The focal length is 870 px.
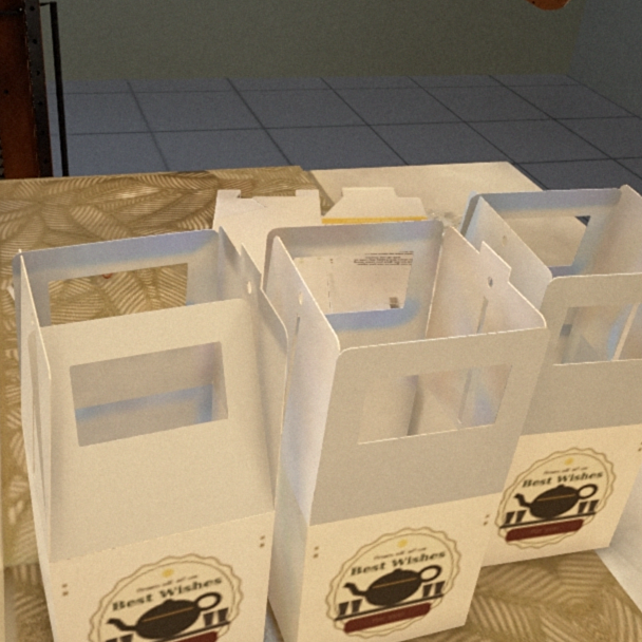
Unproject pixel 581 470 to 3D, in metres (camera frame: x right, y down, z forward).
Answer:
(0.148, 0.085, 0.494)

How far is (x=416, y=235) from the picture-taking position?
44.8 centimetres

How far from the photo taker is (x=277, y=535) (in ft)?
1.481

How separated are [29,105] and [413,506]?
949mm

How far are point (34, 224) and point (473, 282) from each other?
0.533 m

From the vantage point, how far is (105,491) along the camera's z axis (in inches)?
14.48

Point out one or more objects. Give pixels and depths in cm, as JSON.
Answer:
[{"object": "gift box", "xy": [118, 582], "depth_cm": 38.5}]

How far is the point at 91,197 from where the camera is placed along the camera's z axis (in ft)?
2.909

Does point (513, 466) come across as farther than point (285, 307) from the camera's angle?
Yes

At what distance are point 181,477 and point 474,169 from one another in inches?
29.93

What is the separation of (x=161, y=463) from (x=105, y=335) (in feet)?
0.202

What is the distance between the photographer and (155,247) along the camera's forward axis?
1.330 feet

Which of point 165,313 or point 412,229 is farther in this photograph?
point 412,229

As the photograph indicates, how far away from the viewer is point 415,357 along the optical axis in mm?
353

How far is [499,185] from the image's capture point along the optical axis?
102.0 cm

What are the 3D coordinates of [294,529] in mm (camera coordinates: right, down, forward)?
(-13, 100, 418)

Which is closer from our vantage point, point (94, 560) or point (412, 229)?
point (94, 560)

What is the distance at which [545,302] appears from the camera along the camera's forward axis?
0.411 meters
